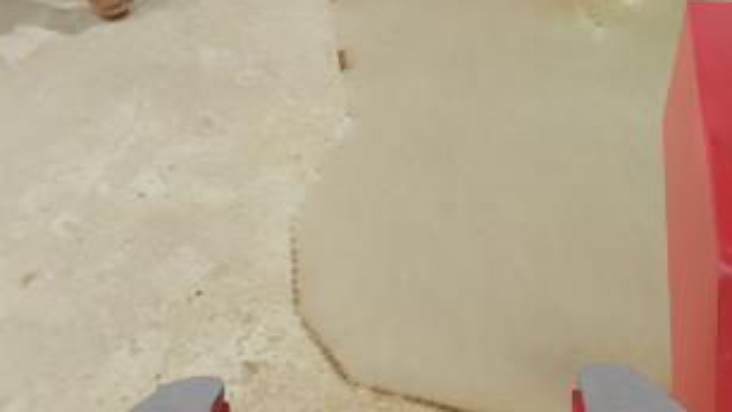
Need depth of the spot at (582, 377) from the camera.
177 mm
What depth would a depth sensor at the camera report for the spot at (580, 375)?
179 mm
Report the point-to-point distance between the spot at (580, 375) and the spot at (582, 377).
2 mm
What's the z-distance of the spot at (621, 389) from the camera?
166 mm
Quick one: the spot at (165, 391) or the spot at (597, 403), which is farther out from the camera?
the spot at (165, 391)
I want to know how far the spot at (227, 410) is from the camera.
188 mm
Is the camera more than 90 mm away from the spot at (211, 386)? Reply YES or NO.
YES
